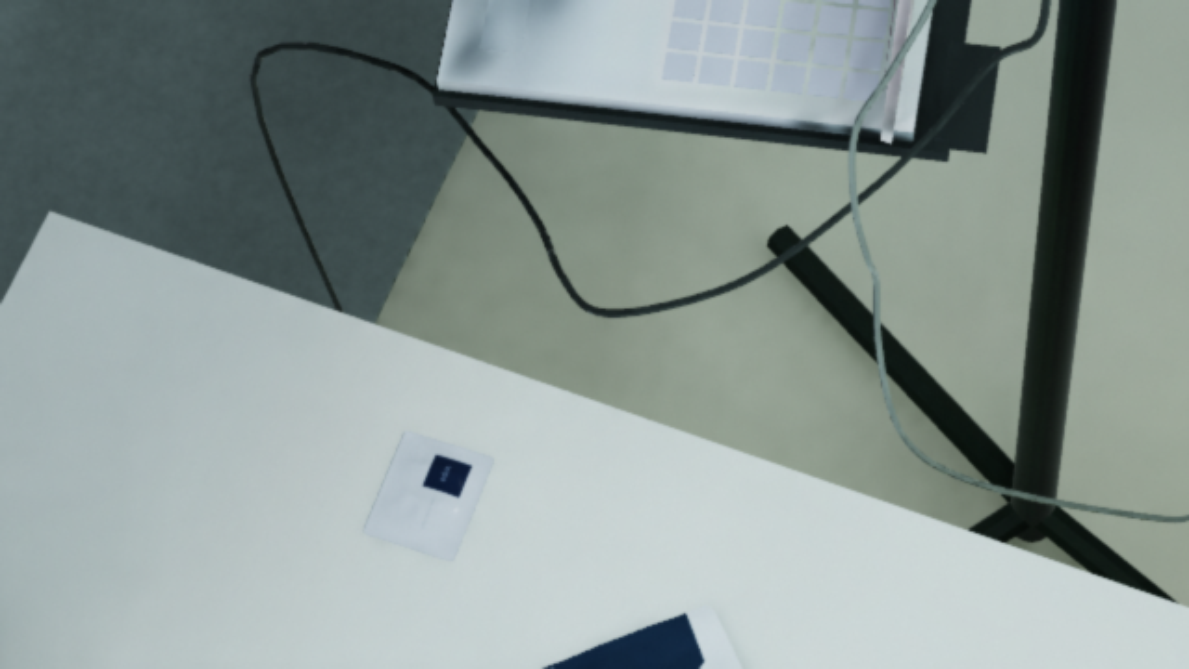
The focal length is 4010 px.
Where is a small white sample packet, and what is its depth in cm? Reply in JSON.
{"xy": [426, 493], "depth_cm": 212.3}
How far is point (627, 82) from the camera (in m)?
2.082
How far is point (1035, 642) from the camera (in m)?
2.071
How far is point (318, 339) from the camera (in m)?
2.169
